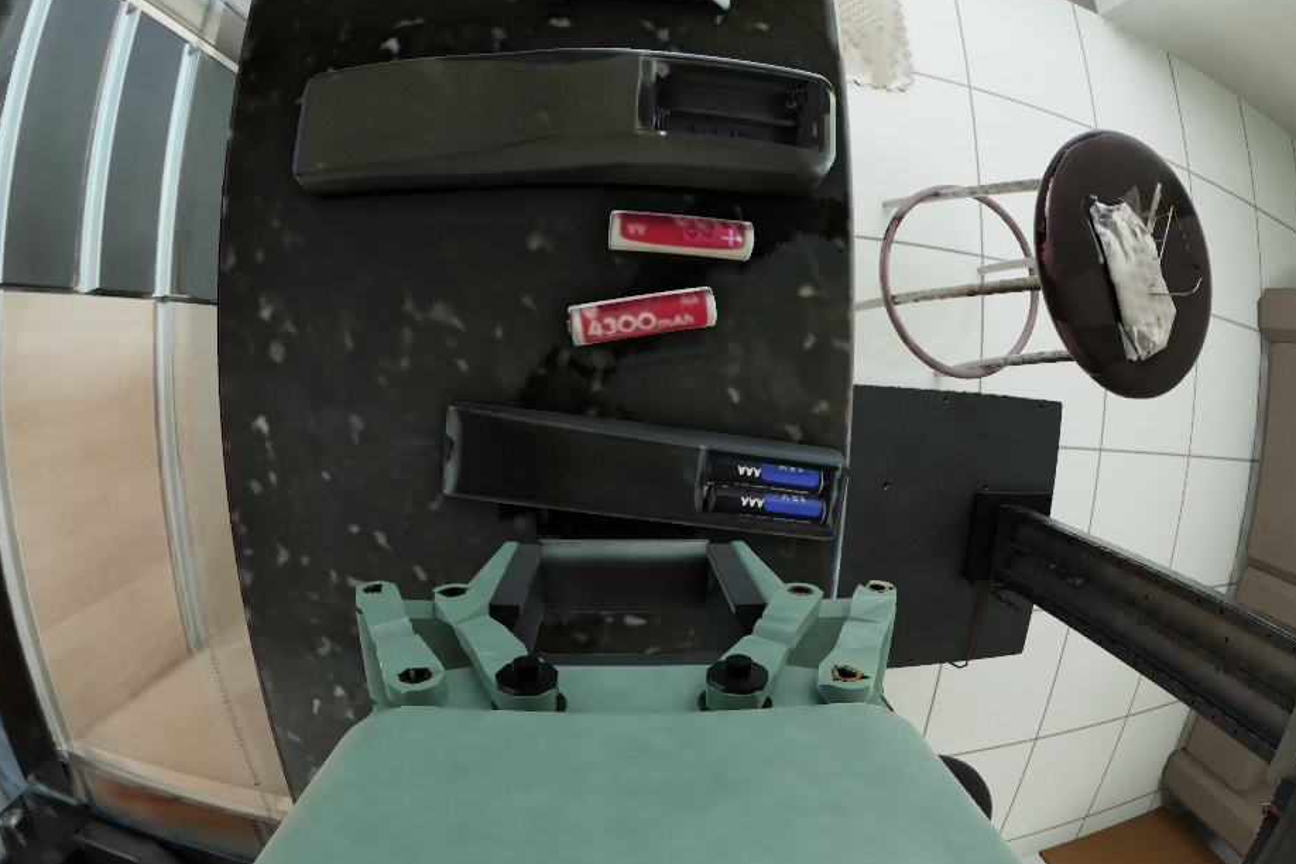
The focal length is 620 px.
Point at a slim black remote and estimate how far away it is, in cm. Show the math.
Pixel: (538, 452)
Edge pixels: (444, 447), (844, 494)
Apparent size = sqrt((844 - 444)^2 + (494 - 447)^2) = 403 px
True size ≈ 14.9 cm
Distance = focal length * true size / apparent size = 620 * 14.9 / 403 = 22.9 cm
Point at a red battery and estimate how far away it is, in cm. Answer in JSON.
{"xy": [724, 236], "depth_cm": 19.9}
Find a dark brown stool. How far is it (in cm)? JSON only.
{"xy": [1094, 161], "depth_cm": 56.5}
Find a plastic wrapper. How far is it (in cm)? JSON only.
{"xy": [1149, 315], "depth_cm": 58.4}
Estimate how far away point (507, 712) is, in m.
0.082
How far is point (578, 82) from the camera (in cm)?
17.2
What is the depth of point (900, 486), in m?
1.001
